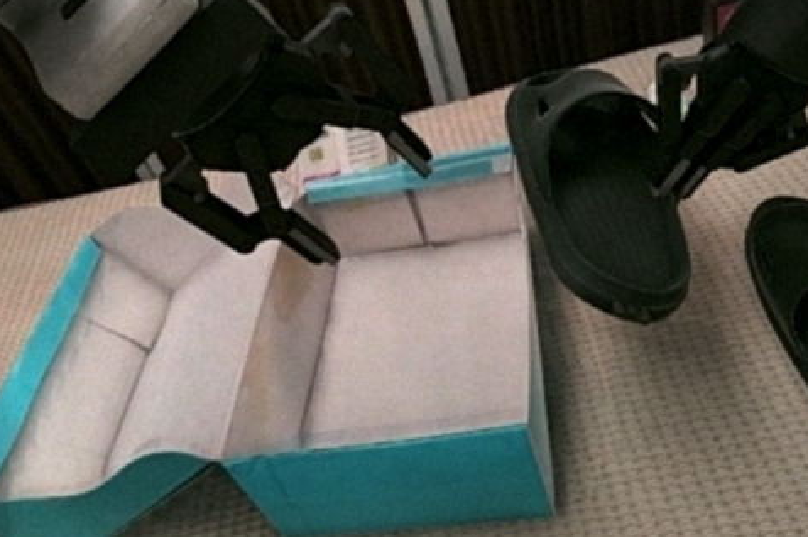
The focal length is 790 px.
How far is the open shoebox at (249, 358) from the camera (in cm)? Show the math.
Actual size ≈ 46.7 cm
Edge pixels: (3, 384), (537, 329)
Apparent size = √((537 - 3)² + (384 - 329)²) = 537 px
Depth = focal length × actual size / apparent size = 790 × 46.7 / 537 = 68.7 cm
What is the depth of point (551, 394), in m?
0.641
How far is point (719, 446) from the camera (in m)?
0.570
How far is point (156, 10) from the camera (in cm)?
28.5
